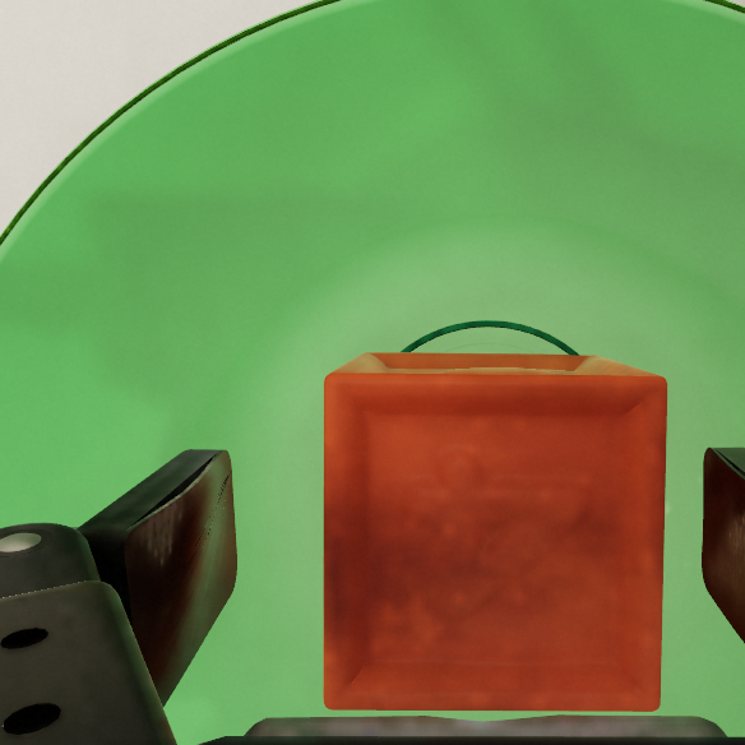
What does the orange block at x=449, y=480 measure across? about 2.1 inches
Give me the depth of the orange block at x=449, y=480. about 4.7 inches
